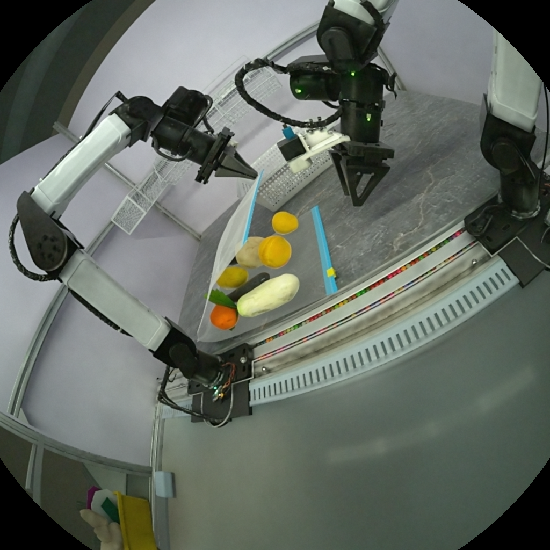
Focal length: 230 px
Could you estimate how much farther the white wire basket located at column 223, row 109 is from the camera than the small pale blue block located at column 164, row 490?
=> It's 38.9 cm deeper.
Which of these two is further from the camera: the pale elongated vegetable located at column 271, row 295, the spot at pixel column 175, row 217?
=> My answer is the spot at pixel column 175, row 217.
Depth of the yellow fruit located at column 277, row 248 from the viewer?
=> 41.5 cm, roughly.
